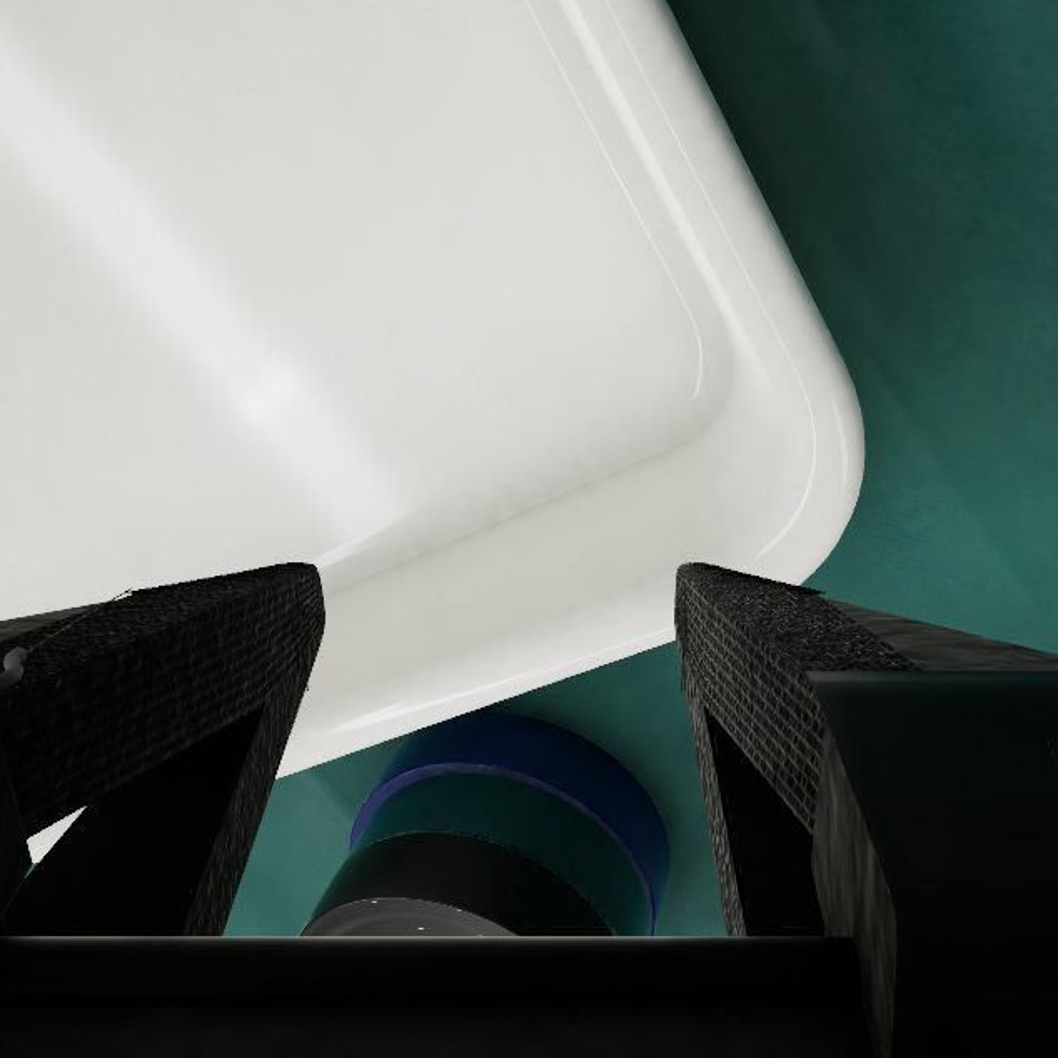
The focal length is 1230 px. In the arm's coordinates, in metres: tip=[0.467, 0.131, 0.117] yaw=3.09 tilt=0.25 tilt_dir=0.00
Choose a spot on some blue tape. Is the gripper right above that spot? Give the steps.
Blue tape: at (566, 756)
Spot straight below the gripper: (659, 335)
Error right in the image ~ -0.018 m
Error up in the image ~ -0.098 m
Image right, in the arm's axes = (cos(yaw), sin(yaw)) = (cos(3.09), sin(3.09)) = (-0.999, 0.052)
Image up, in the arm's axes = (-sin(yaw), cos(yaw)) = (-0.052, -0.999)
Move = error right * image right + error up * image up = -0.018 * (-0.999, 0.052) + (-0.098) * (-0.052, -0.999) = (0.023, 0.097) m
Goal = tip + move = (0.467, 0.131) + (0.023, 0.097) = (0.490, 0.228) m
Length of the move = sqrt(0.023**2 + 0.097**2) = 0.100 m
Lined up (within 0.02 m)? 0.100 >= 0.02, so no
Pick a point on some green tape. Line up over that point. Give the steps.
Green tape: at (501, 808)
Spot straight below the gripper: (659, 335)
Error right in the image ~ -0.026 m
Error up in the image ~ -0.097 m
Image right, in the arm's axes = (cos(yaw), sin(yaw)) = (cos(3.09), sin(3.09)) = (-0.999, 0.052)
Image up, in the arm's axes = (-sin(yaw), cos(yaw)) = (-0.052, -0.999)
Move = error right * image right + error up * image up = -0.026 * (-0.999, 0.052) + (-0.097) * (-0.052, -0.999) = (0.031, 0.096) m
Goal = tip + move = (0.467, 0.131) + (0.031, 0.096) = (0.498, 0.227) m
Length of the move = sqrt(0.031**2 + 0.096**2) = 0.101 m
Already lined up (within 0.02 m)? 0.101 >= 0.02, so no
